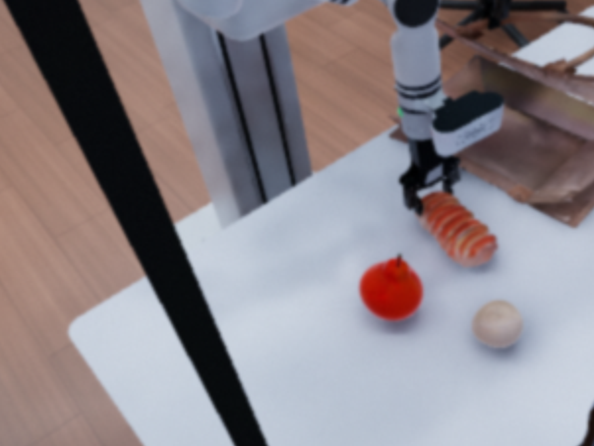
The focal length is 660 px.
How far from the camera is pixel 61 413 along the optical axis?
5.727ft

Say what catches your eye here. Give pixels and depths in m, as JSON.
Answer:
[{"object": "brown handbag", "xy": [557, 160], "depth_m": 1.051}, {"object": "red round fruit", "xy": [378, 295], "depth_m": 0.844}, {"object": "orange striped bread loaf", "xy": [439, 207], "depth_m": 0.954}]

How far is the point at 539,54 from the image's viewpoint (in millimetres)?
1269

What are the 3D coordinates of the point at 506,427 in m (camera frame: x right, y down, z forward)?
(0.251, 0.244, 0.745)

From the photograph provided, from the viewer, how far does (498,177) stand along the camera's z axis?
103.8 centimetres

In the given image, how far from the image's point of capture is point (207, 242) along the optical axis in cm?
104.6

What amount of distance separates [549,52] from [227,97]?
0.62 m

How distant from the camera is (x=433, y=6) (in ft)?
2.41

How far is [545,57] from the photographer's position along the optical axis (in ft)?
4.12

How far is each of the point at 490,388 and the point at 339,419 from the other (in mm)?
193

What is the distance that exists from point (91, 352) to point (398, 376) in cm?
42.6

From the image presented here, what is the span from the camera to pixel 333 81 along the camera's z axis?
8.623ft

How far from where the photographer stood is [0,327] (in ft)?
6.54

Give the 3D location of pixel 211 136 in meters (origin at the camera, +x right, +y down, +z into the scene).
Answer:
(-0.153, -0.156, 1.279)
